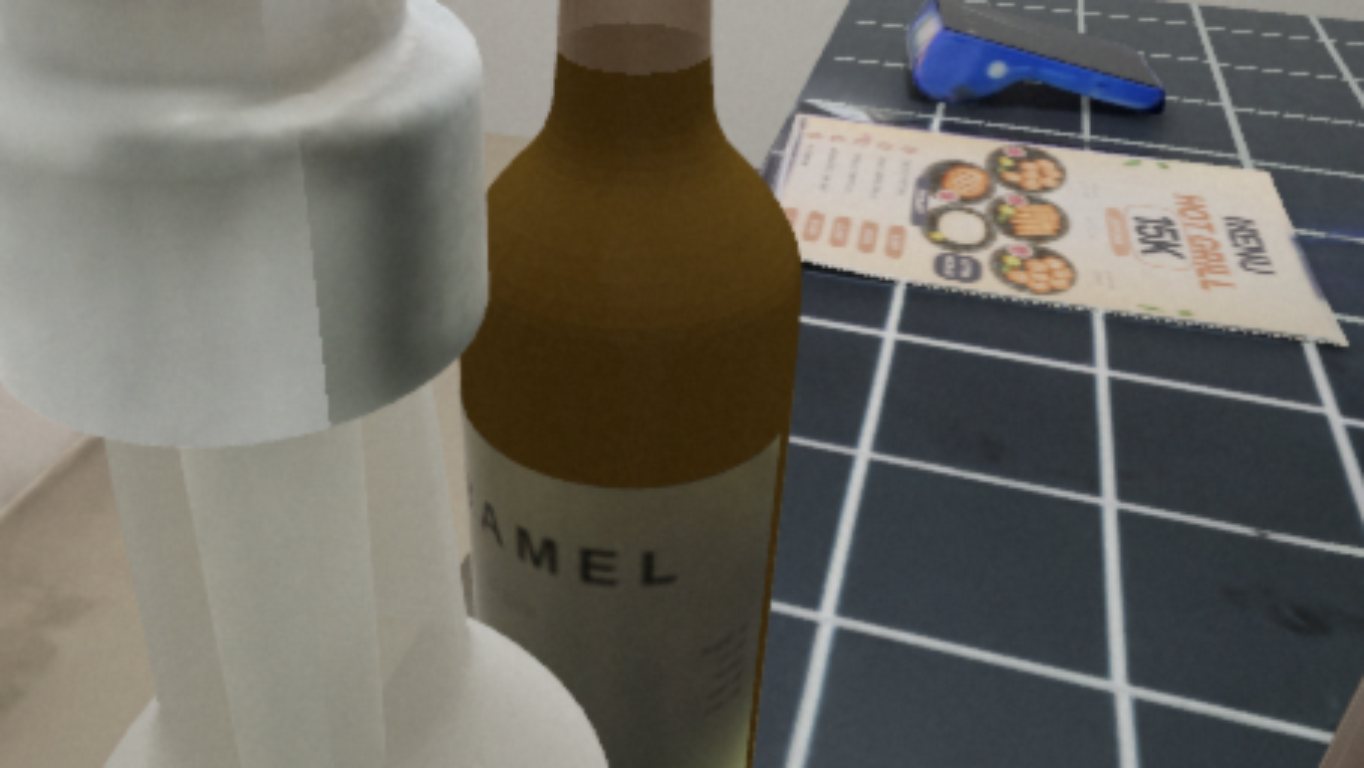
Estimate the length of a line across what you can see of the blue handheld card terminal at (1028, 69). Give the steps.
Physical size ≈ 18.5 cm
Edges: (906, 39), (1165, 104)
Apparent size = √((1165 − 906)² + (104 − 39)²) = 267 px
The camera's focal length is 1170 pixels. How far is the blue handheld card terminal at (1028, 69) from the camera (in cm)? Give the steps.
Distance from the camera = focal length × physical size / apparent size = 1170 × 18.5 / 267 = 81.1 cm
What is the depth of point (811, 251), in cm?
63.5
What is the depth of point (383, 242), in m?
0.091
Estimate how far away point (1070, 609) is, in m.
0.421
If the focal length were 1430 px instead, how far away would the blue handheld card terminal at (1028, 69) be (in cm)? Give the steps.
Distance from the camera = focal length × physical size / apparent size = 1430 × 18.5 / 267 = 99.1 cm
